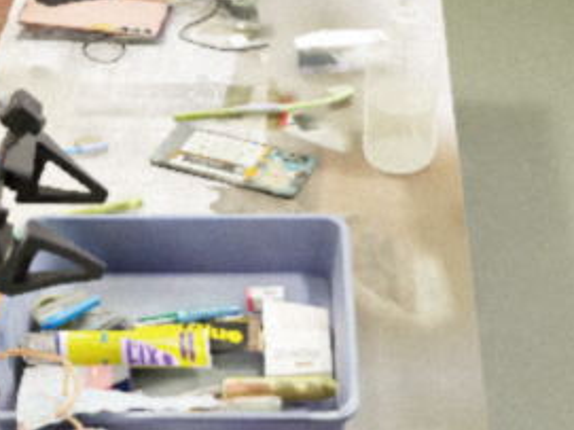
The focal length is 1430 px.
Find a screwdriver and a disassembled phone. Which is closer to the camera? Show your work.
Screwdriver: at (316, 384), depth ≈ 116.1 cm
Disassembled phone: at (210, 153), depth ≈ 145.5 cm
Compare the depths: 116.1 < 145.5
Closer to the camera: screwdriver
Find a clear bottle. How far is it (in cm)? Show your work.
Location: (403, 145)
Opposite edges: (364, 99), (438, 102)
Apparent size = √((438 − 364)² + (102 − 99)²) = 74 px
Real size ≈ 7.1 cm
Distance = focal length × real size ÷ apparent size = 1430 × 7.1 ÷ 74 = 137.2 cm
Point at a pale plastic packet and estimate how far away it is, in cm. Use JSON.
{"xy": [43, 405], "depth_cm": 108.8}
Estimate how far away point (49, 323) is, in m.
1.228
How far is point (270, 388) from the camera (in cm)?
116.2
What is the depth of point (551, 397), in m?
2.299
